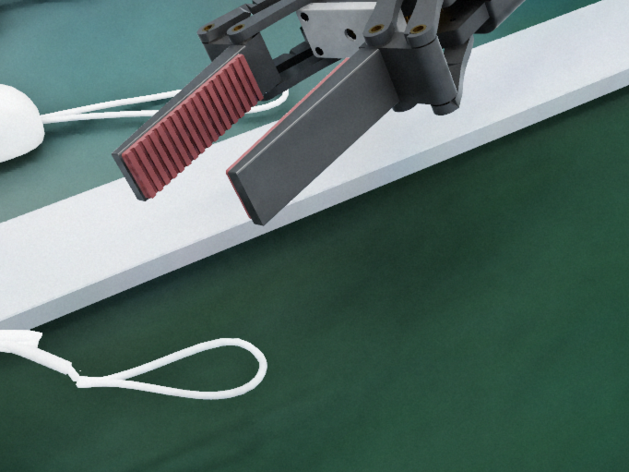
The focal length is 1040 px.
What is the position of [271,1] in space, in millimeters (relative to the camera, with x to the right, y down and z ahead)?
(-18, -100, 443)

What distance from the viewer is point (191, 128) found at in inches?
16.01

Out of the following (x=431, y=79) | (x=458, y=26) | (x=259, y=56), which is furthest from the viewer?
(x=259, y=56)

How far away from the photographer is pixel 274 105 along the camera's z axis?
535 millimetres

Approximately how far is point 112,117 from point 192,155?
12.8 centimetres

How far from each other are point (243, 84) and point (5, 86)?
136 millimetres

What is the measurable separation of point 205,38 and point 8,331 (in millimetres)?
145

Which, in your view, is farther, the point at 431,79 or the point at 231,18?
the point at 231,18

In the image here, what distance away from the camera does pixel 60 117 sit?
514 mm

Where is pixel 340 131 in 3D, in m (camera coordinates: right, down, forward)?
(0.009, -0.037, 0.368)

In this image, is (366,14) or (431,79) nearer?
(431,79)

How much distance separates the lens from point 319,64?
44.4 cm

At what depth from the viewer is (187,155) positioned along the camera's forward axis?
407 mm

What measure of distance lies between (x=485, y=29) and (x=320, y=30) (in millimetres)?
67

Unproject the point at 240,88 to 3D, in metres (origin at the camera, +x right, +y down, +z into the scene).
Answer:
(-0.030, -0.060, 0.421)

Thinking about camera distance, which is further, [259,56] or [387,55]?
[259,56]

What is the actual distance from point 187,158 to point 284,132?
0.07m

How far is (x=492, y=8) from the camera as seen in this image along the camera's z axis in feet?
1.34

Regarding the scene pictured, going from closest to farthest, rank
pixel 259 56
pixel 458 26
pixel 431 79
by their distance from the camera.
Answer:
pixel 431 79, pixel 458 26, pixel 259 56

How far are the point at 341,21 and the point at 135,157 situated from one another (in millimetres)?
101

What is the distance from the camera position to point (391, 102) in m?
0.38

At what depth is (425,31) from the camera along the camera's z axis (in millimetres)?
358

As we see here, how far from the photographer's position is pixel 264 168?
34.8 centimetres
